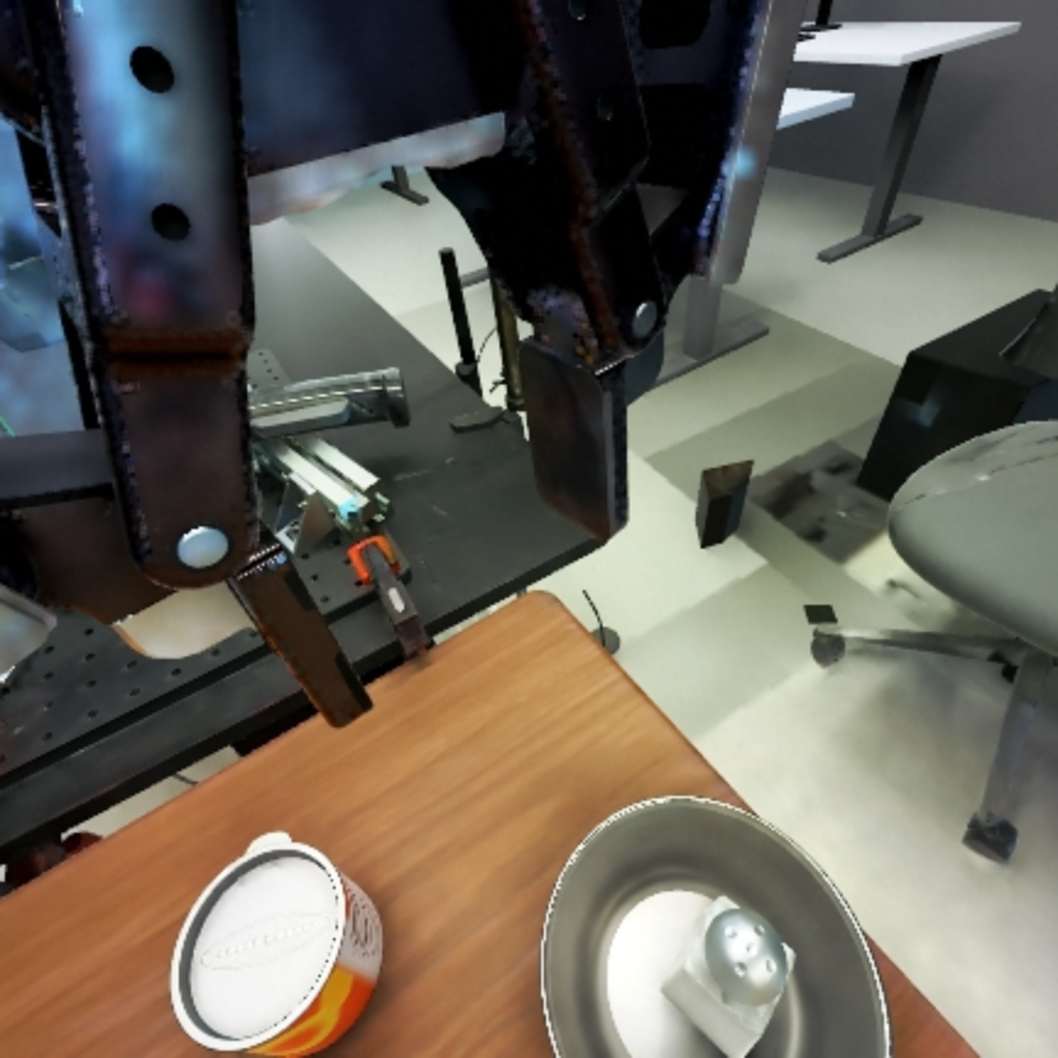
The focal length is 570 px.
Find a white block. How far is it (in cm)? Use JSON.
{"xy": [731, 997], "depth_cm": 19.0}
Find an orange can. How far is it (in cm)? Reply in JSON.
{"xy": [363, 926], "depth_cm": 23.9}
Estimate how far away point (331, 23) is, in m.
0.047
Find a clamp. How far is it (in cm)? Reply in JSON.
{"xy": [415, 640], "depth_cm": 35.8}
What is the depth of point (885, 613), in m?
1.287
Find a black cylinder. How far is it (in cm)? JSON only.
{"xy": [334, 393], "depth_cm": 46.2}
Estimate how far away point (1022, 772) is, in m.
1.027
